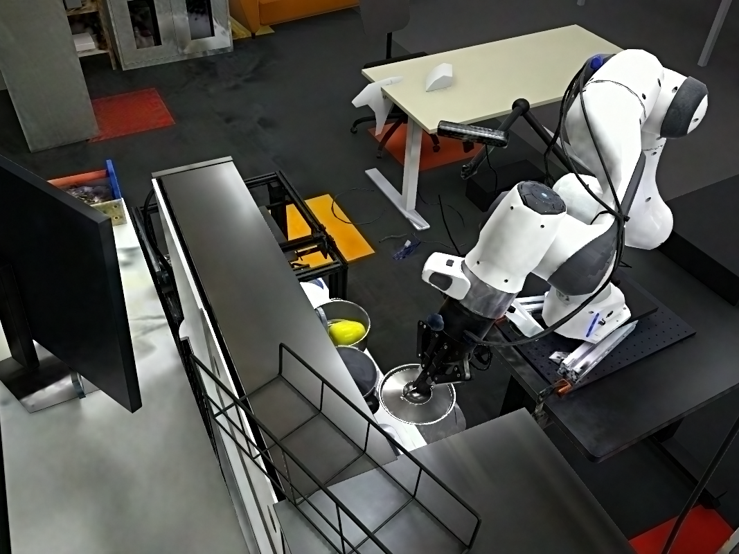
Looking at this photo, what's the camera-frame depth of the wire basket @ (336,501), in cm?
49.6 centimetres.
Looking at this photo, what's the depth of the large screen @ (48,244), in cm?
97.5 centimetres.
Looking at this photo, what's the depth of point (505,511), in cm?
61.3 centimetres.
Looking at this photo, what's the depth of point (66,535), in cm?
100.3 centimetres.
